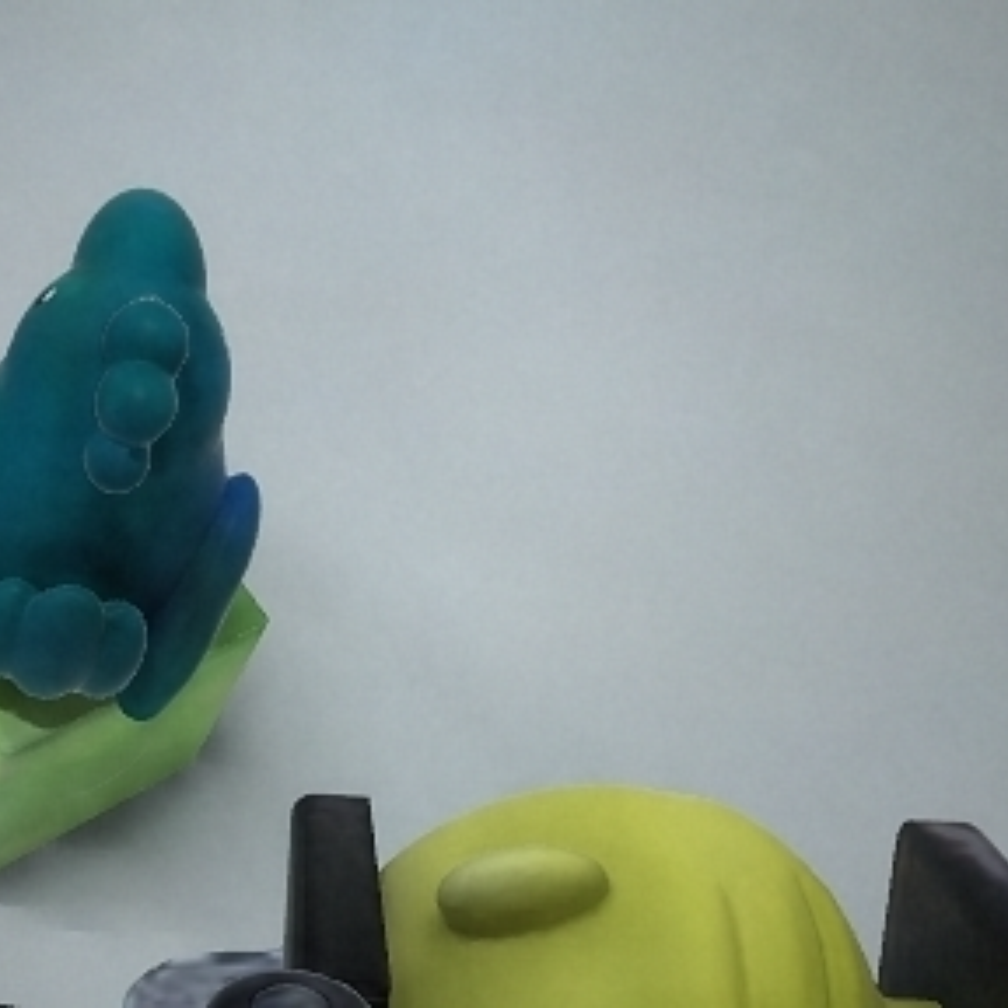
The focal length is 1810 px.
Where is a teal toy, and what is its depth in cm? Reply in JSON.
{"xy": [117, 418], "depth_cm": 24.4}
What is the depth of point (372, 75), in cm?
49.4
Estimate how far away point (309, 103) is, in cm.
47.9
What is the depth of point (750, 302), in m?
0.491
